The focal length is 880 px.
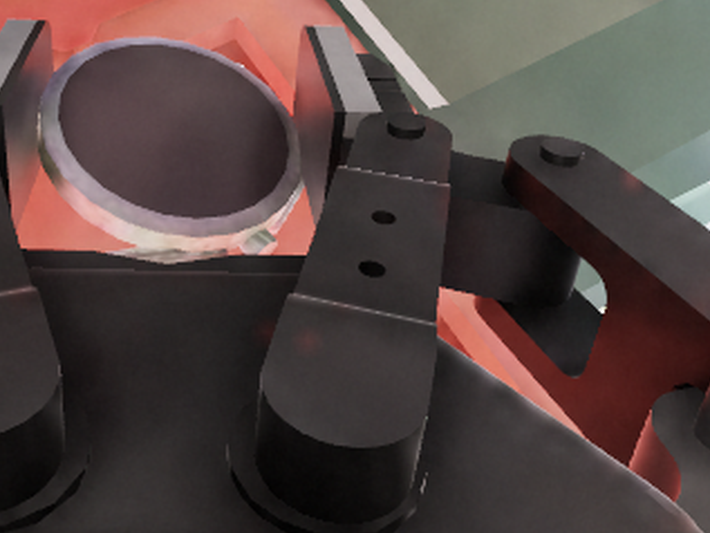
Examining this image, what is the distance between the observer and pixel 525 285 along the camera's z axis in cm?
12.0

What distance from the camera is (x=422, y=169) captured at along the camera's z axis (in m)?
0.109

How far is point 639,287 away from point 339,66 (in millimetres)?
57

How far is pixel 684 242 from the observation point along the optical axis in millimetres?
102

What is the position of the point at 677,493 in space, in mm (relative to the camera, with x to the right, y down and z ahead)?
(27, 19, 85)

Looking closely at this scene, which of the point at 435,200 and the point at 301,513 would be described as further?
the point at 435,200

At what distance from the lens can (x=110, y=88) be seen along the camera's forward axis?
143mm

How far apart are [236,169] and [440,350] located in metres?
0.070

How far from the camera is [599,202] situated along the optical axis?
10.7 centimetres

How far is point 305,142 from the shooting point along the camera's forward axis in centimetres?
14.6

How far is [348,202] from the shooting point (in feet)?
0.297

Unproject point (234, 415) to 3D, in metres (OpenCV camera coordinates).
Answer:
(-0.010, 0.012, 0.073)

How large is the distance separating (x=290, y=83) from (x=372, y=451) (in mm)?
192

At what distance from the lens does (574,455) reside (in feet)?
0.248

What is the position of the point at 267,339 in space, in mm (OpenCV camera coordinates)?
(-8, 6, 81)

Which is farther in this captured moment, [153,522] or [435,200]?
[435,200]

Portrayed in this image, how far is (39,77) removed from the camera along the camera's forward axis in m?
0.135

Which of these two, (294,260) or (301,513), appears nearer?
(301,513)

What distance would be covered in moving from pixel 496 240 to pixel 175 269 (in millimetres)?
45

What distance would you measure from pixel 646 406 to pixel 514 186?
1.15 inches
